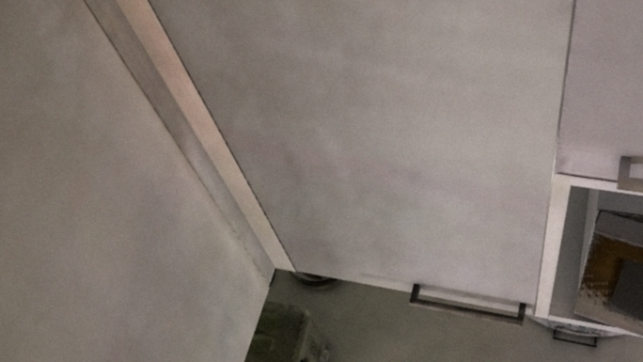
Input: What distance is pixel x=62, y=280 from the camera at?
Output: Roughly 0.737 metres.
Input: Which is further into the scene, pixel x=262, y=282 or pixel x=12, y=150?
Output: Pixel x=262, y=282.
Input: What's the spatial distance between pixel x=62, y=280 and pixel x=581, y=200?
Output: Roughly 0.811 metres.
Input: If I'm looking through this camera, how far away is pixel x=30, y=28?
Output: Roughly 0.649 metres.
Input: Compare the depth of pixel x=2, y=177 and pixel x=125, y=252. Which is farther?
Output: Pixel x=125, y=252.
Input: what is distance between pixel x=125, y=252 and pixel x=12, y=150
Output: Roughly 0.214 metres.
Input: Pixel x=581, y=200 — depth?
Output: Roughly 1.204 metres.
Input: Roughly how far is pixel x=30, y=28 from pixel x=2, y=177 in the actual scene?
Output: Roughly 0.123 metres.
